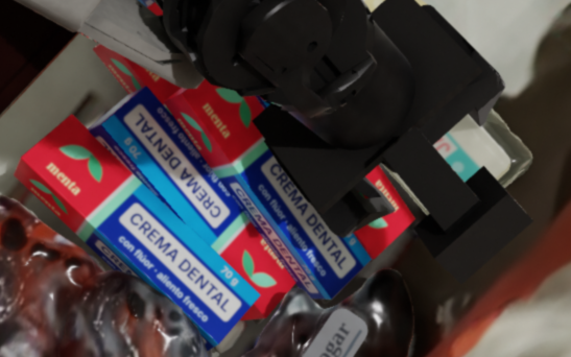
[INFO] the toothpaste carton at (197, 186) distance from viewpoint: 54.5cm
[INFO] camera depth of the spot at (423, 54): 46.4cm
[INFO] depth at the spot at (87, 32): 35.2cm
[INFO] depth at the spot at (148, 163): 53.2cm
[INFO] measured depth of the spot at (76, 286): 53.1cm
